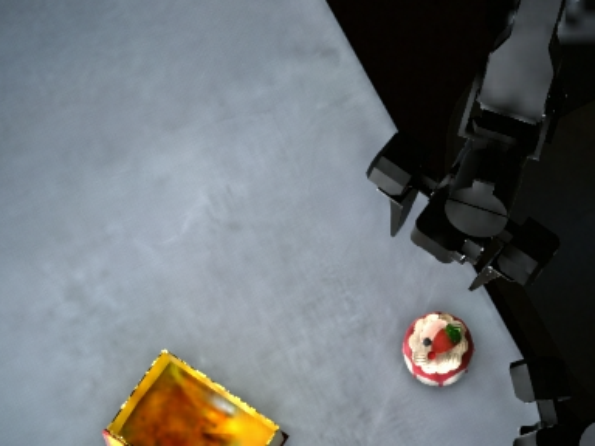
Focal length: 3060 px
What's the depth to the spot at (163, 332)? I need it in feet. No need to be exact. Answer in JSON.
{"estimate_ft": 10}

camera to the strawberry cake located at (440, 361) distance pls
I need it in feet. No need to be exact. Answer in JSON.
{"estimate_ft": 10}

distance from camera to the spot at (110, 293)? I need it in feet. No need to be exact. Answer in JSON.
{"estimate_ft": 10}

Range to the spot at (498, 439)? I need it in feet. No need to be exact. Answer in JSON.
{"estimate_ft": 10}

Depth of the spot at (385, 164) from the viewer? I need it in feet. No need to be exact. Answer in JSON.
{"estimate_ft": 9}

